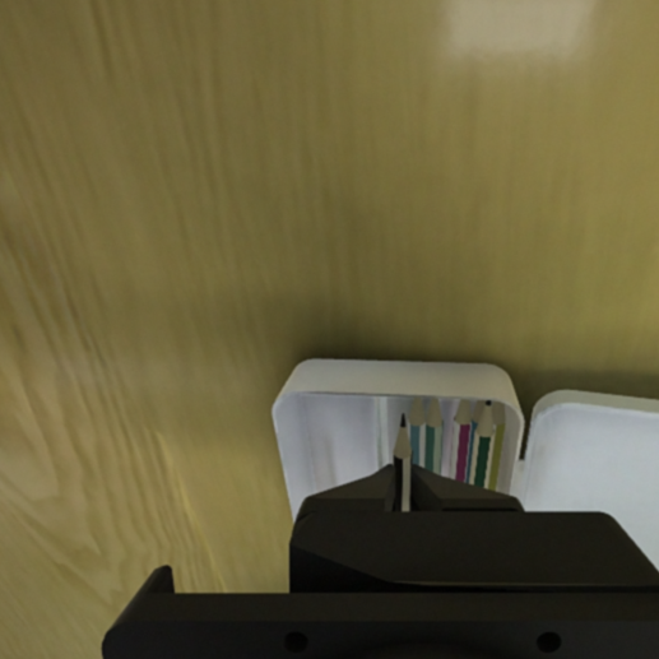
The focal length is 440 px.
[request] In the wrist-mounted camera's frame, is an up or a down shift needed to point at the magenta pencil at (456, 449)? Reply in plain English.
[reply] Should be up.
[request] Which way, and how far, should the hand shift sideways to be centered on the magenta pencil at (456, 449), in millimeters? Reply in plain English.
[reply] Looks like 22 millimetres right.
